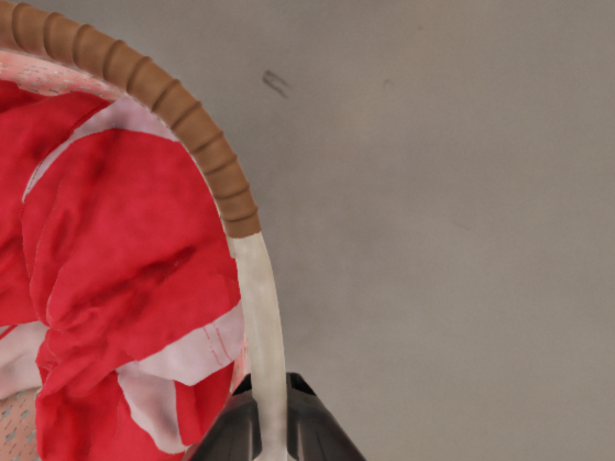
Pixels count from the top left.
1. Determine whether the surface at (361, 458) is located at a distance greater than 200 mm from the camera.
No.
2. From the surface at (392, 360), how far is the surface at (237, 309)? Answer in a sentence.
My estimate is 265 mm.
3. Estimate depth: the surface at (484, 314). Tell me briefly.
About 388 mm from the camera.
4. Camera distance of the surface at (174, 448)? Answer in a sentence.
The camera is 195 mm from the surface at (174, 448).
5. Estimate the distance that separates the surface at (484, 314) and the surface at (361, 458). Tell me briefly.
Roughly 348 mm in a straight line.
